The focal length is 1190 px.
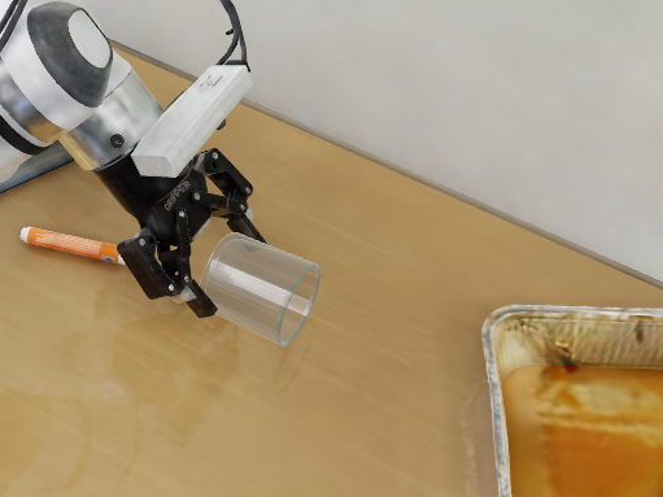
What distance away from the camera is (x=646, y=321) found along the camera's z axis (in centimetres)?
108.9

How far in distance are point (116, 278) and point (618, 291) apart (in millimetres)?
498

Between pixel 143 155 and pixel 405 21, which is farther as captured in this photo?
pixel 405 21

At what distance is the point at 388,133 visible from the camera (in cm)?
128.1

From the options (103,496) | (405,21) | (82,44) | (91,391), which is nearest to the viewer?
(82,44)

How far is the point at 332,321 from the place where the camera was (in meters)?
1.13

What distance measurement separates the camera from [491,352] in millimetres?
1049

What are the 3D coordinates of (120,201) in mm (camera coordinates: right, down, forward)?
(-185, -41, 1043)

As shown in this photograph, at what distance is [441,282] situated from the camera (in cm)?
117.7

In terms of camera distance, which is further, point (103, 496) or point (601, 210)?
point (601, 210)

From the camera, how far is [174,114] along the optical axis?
989 millimetres

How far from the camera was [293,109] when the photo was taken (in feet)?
4.37

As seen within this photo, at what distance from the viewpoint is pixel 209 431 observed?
104.4 centimetres

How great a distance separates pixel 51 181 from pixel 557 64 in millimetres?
523

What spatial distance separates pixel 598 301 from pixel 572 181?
125mm

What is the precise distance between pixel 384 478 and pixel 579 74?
16.34 inches

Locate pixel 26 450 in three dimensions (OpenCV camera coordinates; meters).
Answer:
(-0.260, 0.172, 1.018)

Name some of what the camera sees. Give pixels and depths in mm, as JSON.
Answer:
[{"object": "orange marker", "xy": [99, 249], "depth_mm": 1149}, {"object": "clear glass", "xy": [273, 305], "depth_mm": 1056}]
